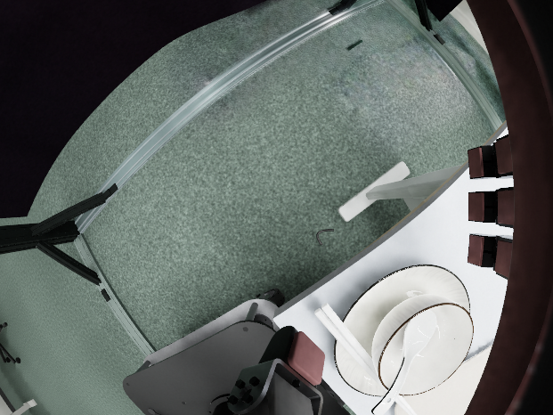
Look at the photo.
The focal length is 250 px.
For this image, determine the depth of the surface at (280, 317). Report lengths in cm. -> 26.9 centimeters
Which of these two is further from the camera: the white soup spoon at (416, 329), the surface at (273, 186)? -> the surface at (273, 186)
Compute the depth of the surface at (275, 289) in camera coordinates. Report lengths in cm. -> 85.0 centimeters
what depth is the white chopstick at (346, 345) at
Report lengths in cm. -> 22.7 centimeters
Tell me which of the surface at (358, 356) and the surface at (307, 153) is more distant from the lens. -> the surface at (307, 153)
